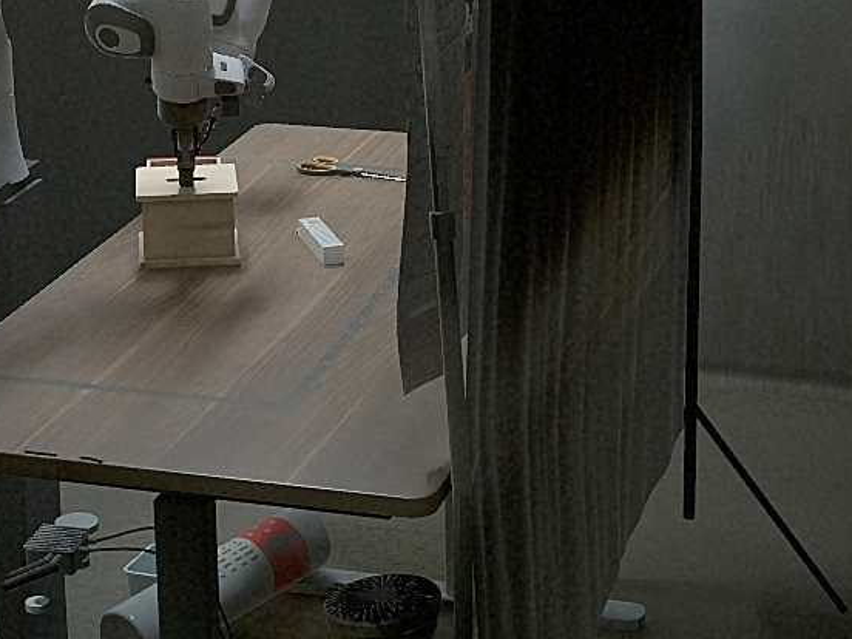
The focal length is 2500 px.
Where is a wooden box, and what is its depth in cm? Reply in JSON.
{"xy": [210, 223], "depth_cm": 365.3}
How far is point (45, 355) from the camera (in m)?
3.328
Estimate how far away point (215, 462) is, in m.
2.960
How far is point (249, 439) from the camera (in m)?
3.024
